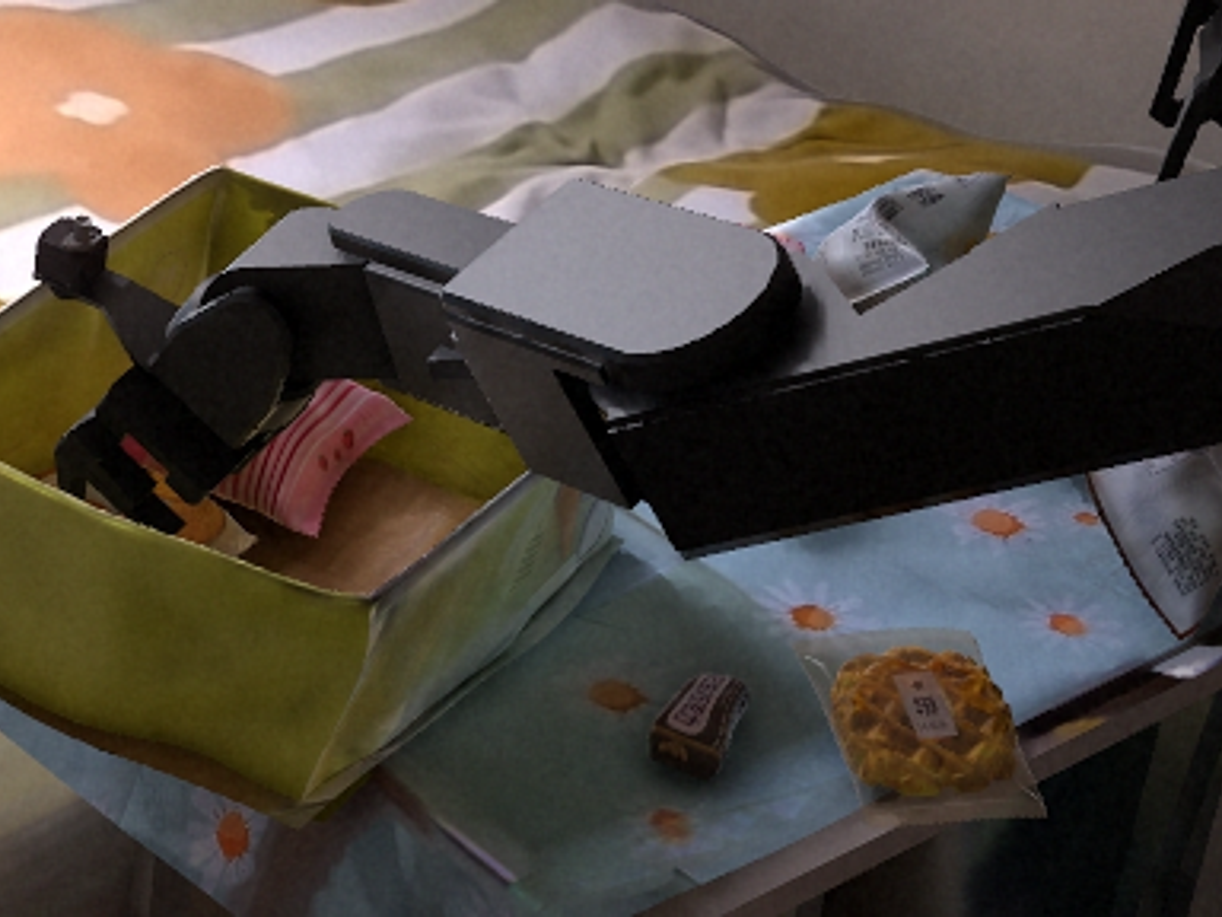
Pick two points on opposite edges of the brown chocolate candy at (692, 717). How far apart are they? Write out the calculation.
Actual size ~ 3.4 cm
Edge pixels: (665, 705), (731, 734)
Size in the image = sqrt((731 - 665)**2 + (734 - 705)**2) = 72 px
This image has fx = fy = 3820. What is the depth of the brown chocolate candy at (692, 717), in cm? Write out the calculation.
Distance = focal length * actual size / size in the image = 3820 * 3.4 / 72 = 180.4 cm
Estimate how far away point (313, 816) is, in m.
1.725
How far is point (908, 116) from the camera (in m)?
2.777
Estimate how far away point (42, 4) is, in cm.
278.8
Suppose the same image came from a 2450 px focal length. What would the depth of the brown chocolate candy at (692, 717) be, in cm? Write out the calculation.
Distance = focal length * actual size / size in the image = 2450 * 3.4 / 72 = 115.7 cm
